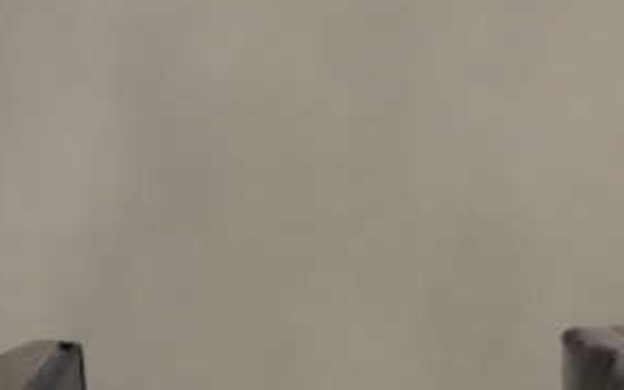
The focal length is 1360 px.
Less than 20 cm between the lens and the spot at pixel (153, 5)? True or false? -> false
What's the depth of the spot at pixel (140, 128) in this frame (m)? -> 0.23
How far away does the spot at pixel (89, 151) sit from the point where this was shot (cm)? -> 23
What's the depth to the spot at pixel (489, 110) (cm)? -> 23
